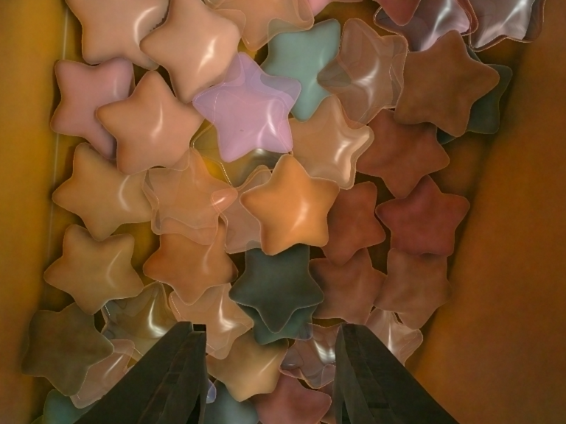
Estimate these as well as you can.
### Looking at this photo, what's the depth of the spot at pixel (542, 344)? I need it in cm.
It's 8.9cm away.

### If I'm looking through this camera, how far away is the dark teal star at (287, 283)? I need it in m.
The camera is 0.109m from the dark teal star at (287, 283).

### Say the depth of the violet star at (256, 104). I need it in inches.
That's 3.7in.

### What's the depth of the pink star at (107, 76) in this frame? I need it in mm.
97mm.

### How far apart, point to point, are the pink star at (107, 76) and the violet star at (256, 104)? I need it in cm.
3.0cm

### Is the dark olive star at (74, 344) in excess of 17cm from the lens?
No

